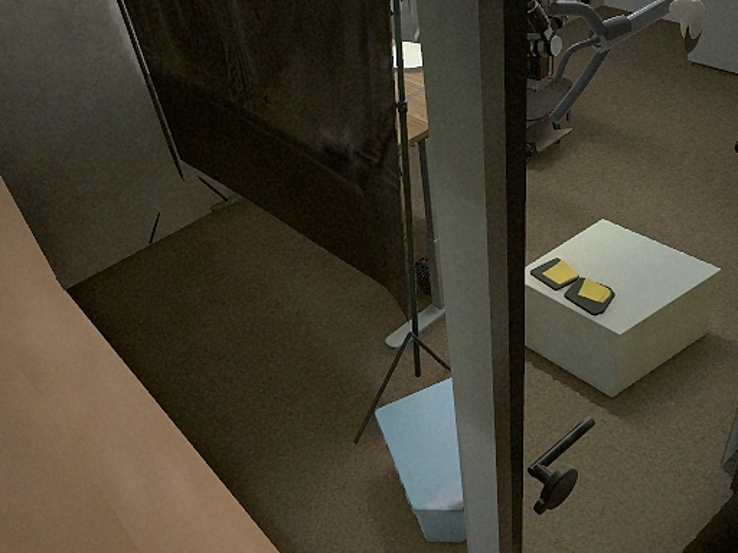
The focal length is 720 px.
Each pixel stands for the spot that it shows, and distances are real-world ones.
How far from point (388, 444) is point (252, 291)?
4.167 feet

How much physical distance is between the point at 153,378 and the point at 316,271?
854 mm

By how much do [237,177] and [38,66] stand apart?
0.905 meters

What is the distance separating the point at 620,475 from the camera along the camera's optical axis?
230.4 cm

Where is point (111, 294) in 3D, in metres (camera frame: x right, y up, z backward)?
(-1.199, -0.084, -3.369)

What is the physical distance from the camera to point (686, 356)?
8.649 ft

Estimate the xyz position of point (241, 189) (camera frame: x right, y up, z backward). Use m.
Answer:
(-0.556, 0.380, -3.148)

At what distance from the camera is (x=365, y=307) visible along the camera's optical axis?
3.068 meters

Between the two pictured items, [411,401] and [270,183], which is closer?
[411,401]

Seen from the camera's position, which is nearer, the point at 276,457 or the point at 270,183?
the point at 276,457

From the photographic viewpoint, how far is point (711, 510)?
2175 mm

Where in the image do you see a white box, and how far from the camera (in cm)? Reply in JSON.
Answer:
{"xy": [669, 304], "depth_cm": 241.9}

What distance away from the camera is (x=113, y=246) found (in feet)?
11.497

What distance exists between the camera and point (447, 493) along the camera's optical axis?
2.054 m

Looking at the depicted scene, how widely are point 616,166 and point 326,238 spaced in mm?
1695

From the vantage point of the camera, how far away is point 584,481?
2305 millimetres

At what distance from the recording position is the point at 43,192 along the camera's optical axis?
3.177 meters

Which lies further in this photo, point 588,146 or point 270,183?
point 588,146
